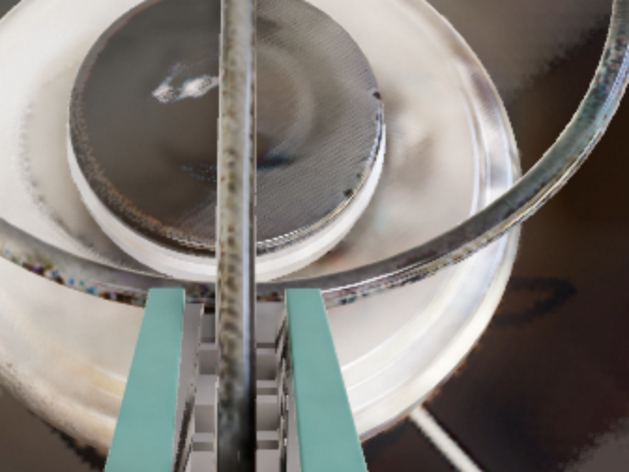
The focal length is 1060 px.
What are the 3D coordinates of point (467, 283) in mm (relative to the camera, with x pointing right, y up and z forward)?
(32, -10, 231)

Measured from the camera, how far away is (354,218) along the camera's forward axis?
22.1cm

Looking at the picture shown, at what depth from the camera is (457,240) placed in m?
0.155

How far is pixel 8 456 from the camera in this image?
21.9 centimetres

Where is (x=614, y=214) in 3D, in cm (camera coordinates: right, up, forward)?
(7.0, 0.5, 25.3)

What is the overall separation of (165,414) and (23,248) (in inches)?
2.27

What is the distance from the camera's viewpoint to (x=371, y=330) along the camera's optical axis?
0.221 meters

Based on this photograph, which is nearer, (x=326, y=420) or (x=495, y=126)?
(x=326, y=420)

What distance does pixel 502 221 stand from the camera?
15.7 centimetres

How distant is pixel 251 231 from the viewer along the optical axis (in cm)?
11.6

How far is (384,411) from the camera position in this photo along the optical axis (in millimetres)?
221

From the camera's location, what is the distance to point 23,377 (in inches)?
8.49

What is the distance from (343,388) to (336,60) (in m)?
0.129

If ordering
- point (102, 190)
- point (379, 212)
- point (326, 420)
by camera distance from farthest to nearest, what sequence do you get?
1. point (379, 212)
2. point (102, 190)
3. point (326, 420)

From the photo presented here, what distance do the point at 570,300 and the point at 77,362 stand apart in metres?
0.110

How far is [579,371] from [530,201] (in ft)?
0.291

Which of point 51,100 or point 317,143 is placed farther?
point 51,100
